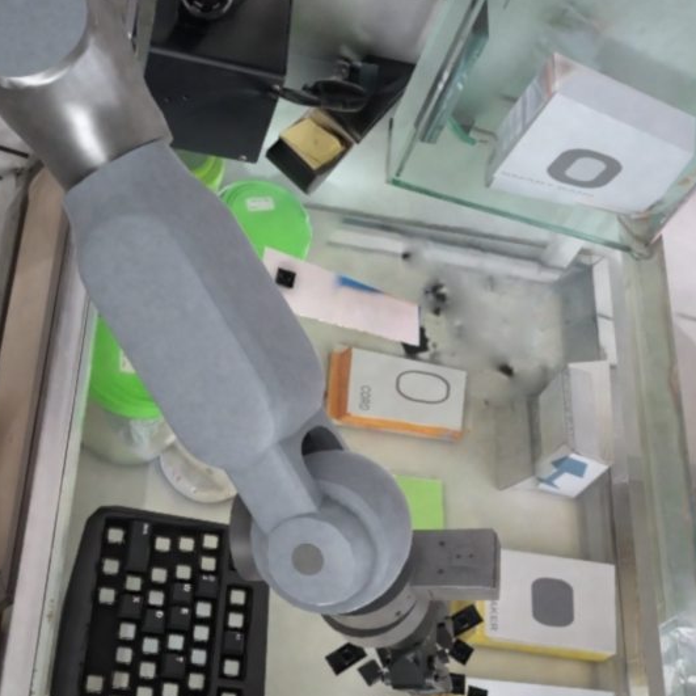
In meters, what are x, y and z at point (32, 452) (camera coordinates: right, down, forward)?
(-0.268, 0.089, 1.052)

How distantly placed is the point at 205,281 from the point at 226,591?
39.5 cm

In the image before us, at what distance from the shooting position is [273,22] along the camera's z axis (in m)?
1.134

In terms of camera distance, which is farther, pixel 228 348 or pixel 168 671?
pixel 168 671

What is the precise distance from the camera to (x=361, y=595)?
709mm

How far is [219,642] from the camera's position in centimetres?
96.6

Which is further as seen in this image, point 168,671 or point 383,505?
point 168,671

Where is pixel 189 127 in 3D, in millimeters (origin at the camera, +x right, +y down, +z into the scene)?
(-149, -207, 1170)

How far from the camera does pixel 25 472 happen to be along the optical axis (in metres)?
1.043

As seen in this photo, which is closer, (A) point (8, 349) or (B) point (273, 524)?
(B) point (273, 524)

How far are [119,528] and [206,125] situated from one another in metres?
0.397

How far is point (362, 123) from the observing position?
50.10 inches

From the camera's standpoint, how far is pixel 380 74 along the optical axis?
51.61 inches

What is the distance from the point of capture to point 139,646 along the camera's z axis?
3.137 ft

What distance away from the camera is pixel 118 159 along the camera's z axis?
69.0 cm

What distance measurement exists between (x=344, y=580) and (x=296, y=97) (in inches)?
22.80

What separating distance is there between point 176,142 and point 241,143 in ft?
0.206
